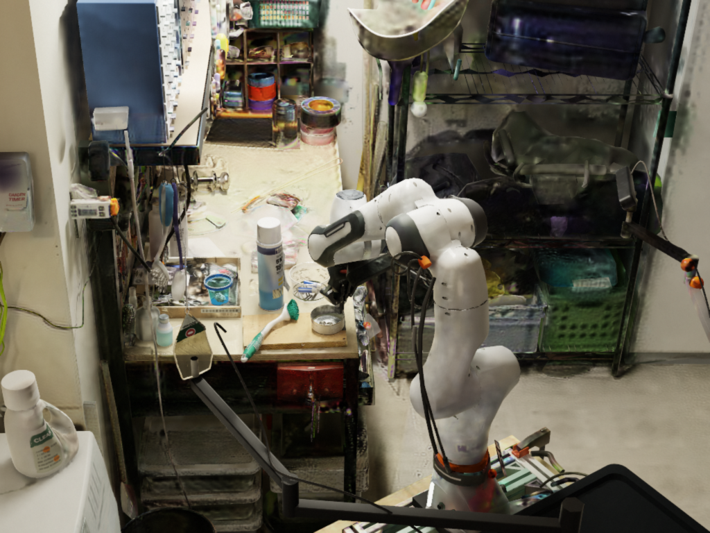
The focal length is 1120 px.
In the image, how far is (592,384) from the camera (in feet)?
13.794

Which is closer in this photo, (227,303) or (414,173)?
(227,303)

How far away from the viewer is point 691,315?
416.8 cm

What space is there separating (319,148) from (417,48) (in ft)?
1.776

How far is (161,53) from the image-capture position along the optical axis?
239.1 cm

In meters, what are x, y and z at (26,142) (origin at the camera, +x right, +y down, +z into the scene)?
(-0.650, -0.244, 2.204)

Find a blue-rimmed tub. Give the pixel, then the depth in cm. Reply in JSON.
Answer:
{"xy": [219, 286], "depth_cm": 298.9}

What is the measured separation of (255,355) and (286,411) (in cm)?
21.2

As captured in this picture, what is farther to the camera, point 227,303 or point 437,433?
point 227,303

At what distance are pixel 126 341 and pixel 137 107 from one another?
661 millimetres

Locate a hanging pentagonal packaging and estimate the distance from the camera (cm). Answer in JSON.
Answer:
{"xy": [195, 342], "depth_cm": 275.5}

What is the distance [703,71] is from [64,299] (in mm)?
2264

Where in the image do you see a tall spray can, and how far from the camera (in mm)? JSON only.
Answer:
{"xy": [269, 268], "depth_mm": 2887}

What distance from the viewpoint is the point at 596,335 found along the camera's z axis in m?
4.174

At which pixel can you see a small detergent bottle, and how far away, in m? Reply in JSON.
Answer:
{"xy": [43, 451], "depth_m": 2.279}

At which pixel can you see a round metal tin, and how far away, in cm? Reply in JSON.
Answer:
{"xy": [328, 313], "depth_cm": 289.3}

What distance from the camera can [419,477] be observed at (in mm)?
3758

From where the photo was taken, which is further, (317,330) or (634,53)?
(634,53)

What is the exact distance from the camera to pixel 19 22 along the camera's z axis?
2.077m

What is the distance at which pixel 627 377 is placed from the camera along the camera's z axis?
13.938 feet

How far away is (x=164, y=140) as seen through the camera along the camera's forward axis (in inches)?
97.93

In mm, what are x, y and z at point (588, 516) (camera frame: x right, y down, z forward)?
(480, 515, 2299)

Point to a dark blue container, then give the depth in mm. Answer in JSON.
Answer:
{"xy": [615, 43], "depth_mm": 3558}
